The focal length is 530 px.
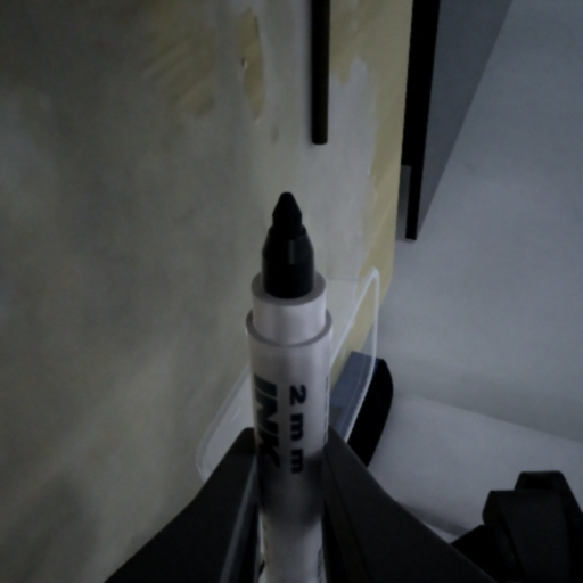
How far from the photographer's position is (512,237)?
797 millimetres

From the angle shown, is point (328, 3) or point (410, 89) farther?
point (410, 89)

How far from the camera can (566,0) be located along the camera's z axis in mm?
1614

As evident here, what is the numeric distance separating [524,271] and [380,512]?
74.0 cm

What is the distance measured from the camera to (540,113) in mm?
1085

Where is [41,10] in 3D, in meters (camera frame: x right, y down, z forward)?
(-0.061, -0.069, 0.129)

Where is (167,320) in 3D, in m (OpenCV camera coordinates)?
(-0.050, 0.012, 0.213)

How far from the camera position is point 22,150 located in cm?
13.3

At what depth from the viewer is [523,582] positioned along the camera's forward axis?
162 mm

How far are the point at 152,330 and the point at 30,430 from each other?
0.059 metres

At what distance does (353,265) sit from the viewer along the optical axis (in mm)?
478

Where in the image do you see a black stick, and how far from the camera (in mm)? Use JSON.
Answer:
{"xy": [320, 90], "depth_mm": 290}

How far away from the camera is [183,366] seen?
0.233 metres

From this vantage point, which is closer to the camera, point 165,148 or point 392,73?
point 165,148

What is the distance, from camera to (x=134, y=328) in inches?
7.62

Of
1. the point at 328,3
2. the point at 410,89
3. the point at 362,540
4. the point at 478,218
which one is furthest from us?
the point at 478,218

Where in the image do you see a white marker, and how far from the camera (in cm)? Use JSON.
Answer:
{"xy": [286, 464], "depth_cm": 9.6}

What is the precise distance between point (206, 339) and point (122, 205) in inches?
3.64

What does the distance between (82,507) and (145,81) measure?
14.9 cm
